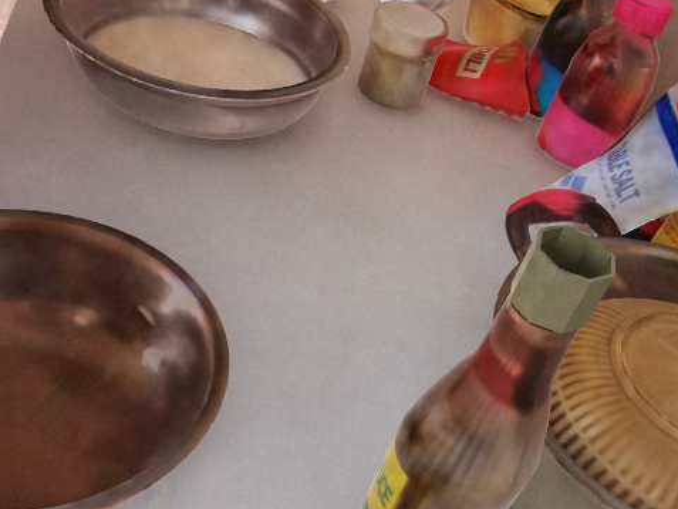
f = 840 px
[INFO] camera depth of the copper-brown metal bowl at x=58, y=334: 49.2 centimeters
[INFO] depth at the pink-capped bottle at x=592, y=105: 75.9 centimeters
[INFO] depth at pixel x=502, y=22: 89.3 centimeters
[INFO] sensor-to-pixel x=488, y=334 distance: 28.3 centimeters
